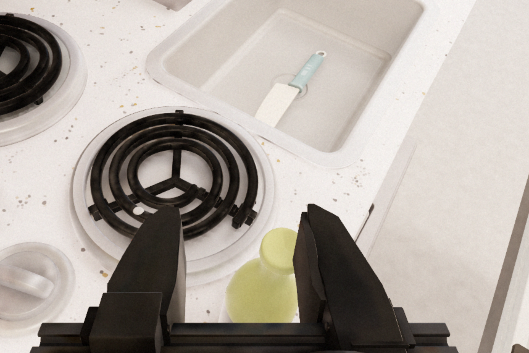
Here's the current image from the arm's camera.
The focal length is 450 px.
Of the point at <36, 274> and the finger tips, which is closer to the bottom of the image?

The point at <36, 274>.

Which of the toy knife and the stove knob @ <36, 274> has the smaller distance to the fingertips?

The stove knob.

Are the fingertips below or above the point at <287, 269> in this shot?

Above.

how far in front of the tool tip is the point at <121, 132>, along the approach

About 147 millimetres.

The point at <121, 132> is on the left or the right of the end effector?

Left.

